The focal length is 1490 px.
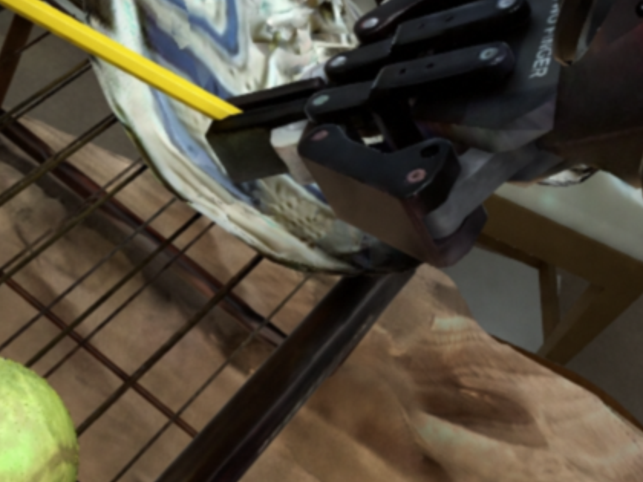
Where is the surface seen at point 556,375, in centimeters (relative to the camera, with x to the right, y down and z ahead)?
(17.3, 9.9, 109.3)

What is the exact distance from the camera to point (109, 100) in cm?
60.4

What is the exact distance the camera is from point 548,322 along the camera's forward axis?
79.80 inches

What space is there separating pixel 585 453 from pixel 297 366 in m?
0.530

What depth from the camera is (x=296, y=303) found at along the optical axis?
1046mm

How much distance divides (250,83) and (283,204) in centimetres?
5.1

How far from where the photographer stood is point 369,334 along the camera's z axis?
1047 mm

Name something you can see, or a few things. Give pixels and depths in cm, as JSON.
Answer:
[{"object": "shoe rack", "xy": [329, 348], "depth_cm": 82.0}]

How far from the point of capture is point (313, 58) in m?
0.587

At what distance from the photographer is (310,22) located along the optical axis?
59.2 cm

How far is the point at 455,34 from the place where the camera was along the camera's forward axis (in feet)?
1.413

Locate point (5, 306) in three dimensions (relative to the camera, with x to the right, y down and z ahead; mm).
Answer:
(-197, 41, 932)

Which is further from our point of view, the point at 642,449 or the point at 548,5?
the point at 642,449

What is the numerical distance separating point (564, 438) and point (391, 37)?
640 millimetres

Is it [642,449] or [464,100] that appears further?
[642,449]

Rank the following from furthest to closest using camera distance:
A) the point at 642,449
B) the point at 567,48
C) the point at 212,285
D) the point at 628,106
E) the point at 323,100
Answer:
the point at 642,449
the point at 212,285
the point at 323,100
the point at 628,106
the point at 567,48

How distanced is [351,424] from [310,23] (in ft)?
1.408

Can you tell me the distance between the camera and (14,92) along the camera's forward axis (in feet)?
7.177
